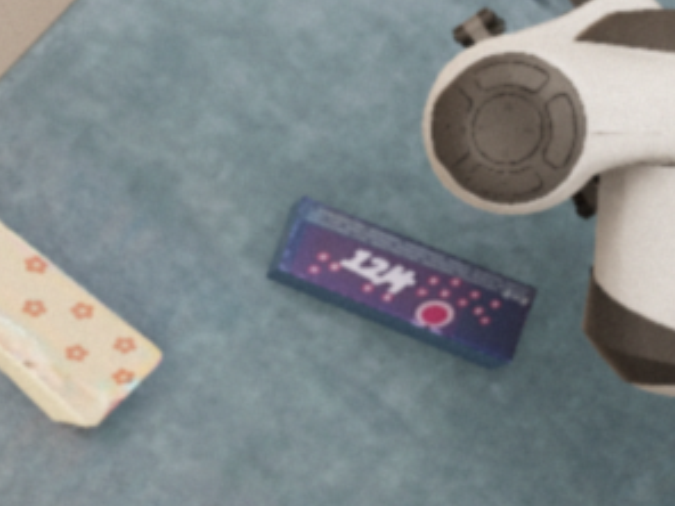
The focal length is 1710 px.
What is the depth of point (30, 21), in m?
1.892
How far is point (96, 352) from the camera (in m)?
1.065
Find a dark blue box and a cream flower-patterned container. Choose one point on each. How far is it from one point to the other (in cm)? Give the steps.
Dark blue box: at (420, 279), depth ~ 108.7 cm
Cream flower-patterned container: at (3, 288), depth ~ 106.5 cm
Offset across the image ~ 26.4 cm
Depth offset = 108.7 - 106.5 = 2.2 cm
Distance = sqrt(offset across the image**2 + depth offset**2) = sqrt(26.4**2 + 2.2**2) = 26.5 cm
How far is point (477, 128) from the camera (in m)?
0.779
